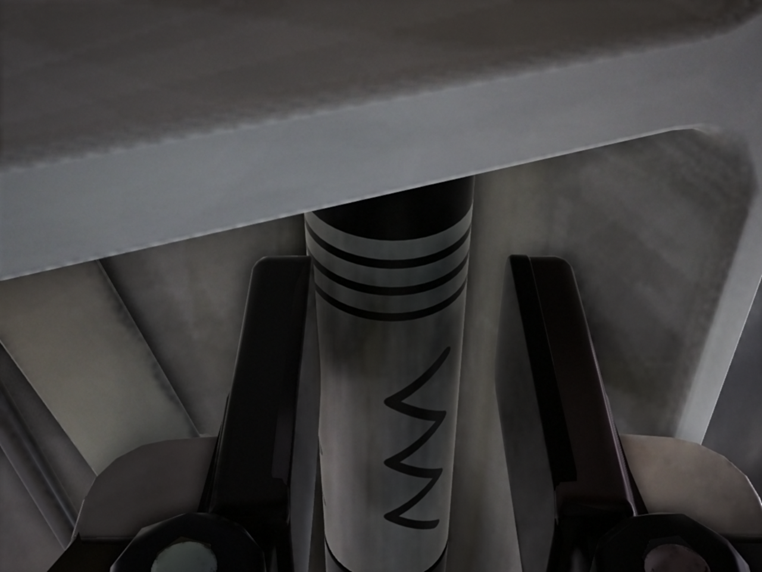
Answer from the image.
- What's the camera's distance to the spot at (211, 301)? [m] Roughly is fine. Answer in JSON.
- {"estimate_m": 0.12}
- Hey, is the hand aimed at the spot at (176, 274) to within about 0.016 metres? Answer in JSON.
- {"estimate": false}
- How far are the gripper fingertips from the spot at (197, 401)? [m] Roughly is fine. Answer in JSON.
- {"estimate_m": 0.04}
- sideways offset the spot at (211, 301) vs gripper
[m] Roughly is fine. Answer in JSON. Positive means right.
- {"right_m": -0.03}
